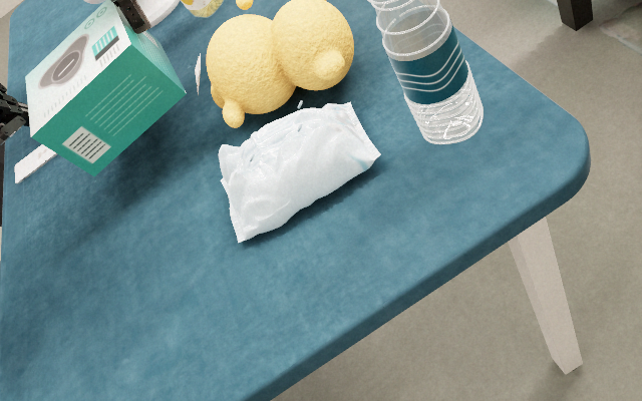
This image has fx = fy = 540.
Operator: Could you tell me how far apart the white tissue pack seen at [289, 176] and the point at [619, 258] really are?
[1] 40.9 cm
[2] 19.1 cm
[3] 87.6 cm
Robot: [3]
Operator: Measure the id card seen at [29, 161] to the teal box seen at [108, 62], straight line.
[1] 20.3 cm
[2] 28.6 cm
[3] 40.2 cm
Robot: [3]
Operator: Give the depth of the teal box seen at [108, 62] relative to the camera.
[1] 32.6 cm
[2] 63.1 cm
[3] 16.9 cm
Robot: [2]
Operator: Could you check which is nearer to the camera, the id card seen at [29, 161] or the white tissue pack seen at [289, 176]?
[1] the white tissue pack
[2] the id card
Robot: [1]
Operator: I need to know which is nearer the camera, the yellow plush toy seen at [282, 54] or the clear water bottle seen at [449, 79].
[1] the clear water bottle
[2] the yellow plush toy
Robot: [1]
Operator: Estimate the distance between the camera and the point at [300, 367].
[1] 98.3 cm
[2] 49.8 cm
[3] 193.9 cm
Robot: [2]
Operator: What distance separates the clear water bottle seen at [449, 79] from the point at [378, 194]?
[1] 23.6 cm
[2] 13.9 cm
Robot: [2]
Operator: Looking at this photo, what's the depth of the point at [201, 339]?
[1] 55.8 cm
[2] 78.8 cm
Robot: [1]
